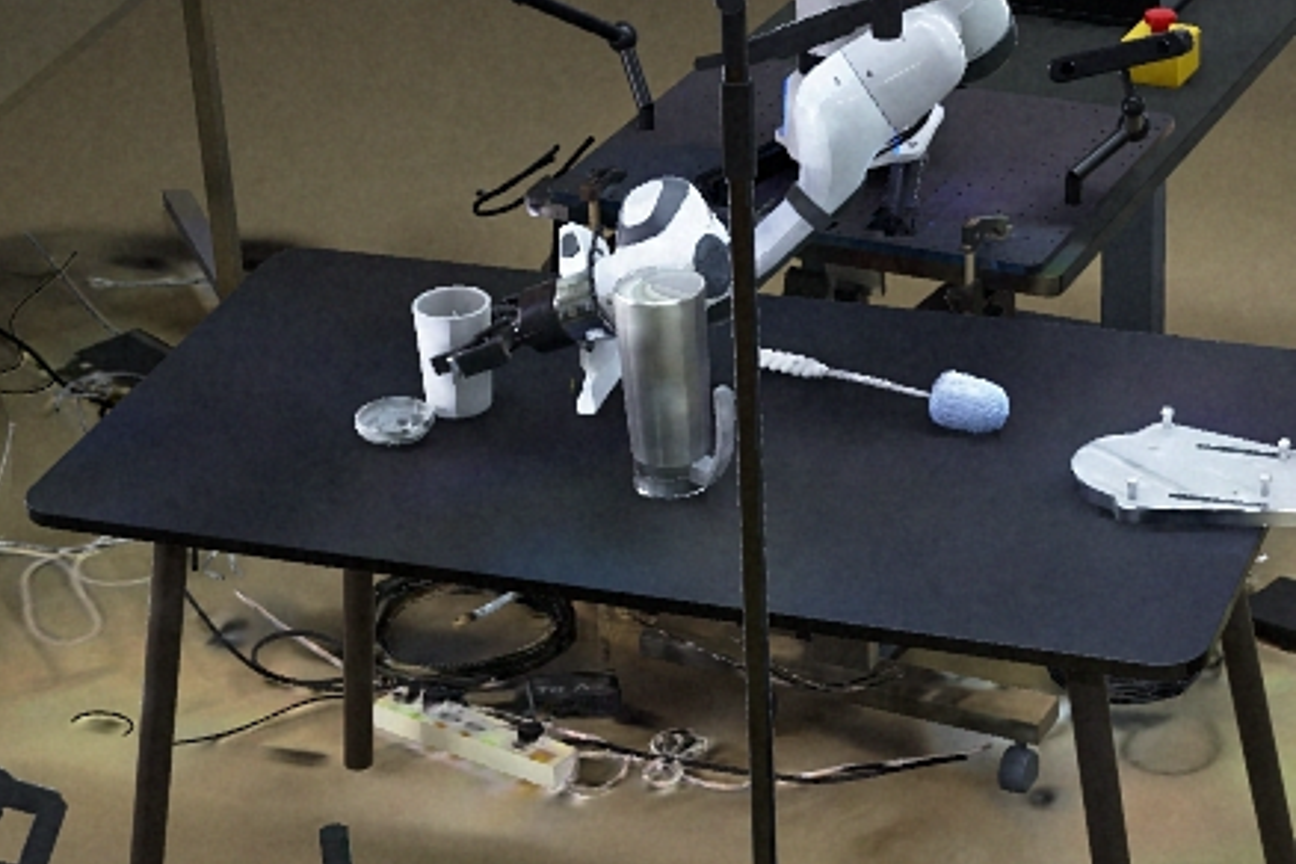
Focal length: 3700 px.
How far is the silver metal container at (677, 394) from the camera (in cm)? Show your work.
Actual size ≈ 24.5 cm
Opposite edges: (663, 266), (689, 496)
Apparent size = √((689 - 663)² + (496 - 266)²) = 231 px
Depth = focal length · actual size / apparent size = 3700 · 24.5 / 231 = 392.4 cm
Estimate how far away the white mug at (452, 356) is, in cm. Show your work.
Actual size ≈ 14.4 cm
Opposite edges: (452, 287), (452, 417)
Apparent size = 417 - 287 = 130 px
Depth = focal length · actual size / apparent size = 3700 · 14.4 / 130 = 409.8 cm
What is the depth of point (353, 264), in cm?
446.2
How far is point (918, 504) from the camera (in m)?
3.833
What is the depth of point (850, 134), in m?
3.935
